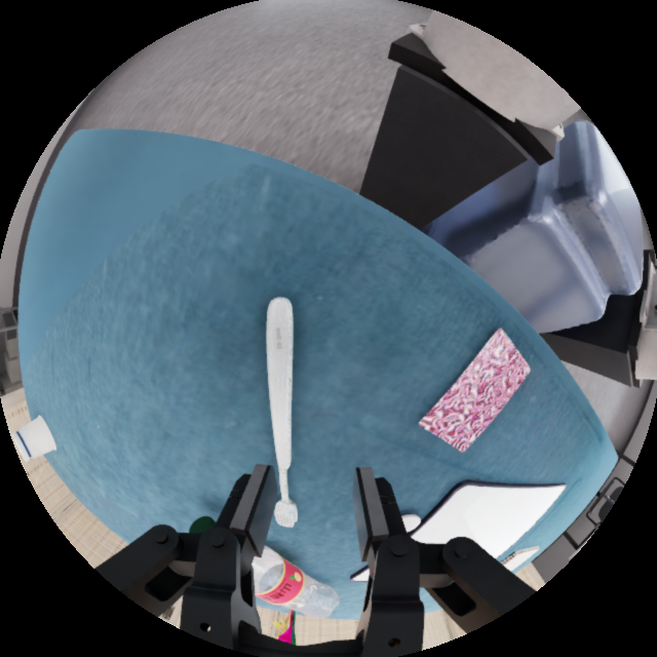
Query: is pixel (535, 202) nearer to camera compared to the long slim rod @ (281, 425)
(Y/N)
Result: N
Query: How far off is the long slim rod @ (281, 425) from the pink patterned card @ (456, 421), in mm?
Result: Around 122 millimeters
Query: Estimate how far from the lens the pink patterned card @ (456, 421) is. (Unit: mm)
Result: Around 140 millimeters
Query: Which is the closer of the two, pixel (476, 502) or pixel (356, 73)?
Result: Pixel (476, 502)
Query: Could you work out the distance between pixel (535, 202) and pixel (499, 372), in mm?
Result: Around 224 millimeters
